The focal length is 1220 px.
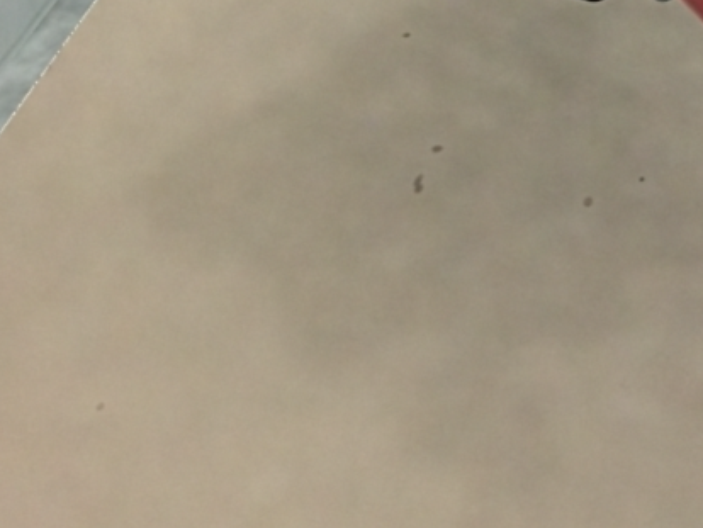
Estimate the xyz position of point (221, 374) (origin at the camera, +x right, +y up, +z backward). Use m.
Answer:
(-0.050, -0.044, -0.504)

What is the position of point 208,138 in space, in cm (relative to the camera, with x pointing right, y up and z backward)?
(-6.7, 6.1, -60.7)

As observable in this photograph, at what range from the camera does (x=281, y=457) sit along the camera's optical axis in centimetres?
46.9

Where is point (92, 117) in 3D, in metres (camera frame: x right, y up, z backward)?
(-0.127, 0.073, -0.638)

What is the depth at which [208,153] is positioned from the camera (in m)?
0.599

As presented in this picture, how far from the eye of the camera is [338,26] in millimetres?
645

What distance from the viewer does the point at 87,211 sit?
1.936 feet

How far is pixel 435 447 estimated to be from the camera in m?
0.454

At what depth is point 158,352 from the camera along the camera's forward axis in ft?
1.706

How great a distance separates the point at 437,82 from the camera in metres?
0.596

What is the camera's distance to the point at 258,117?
0.608 m

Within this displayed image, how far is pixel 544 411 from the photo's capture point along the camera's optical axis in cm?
45.2
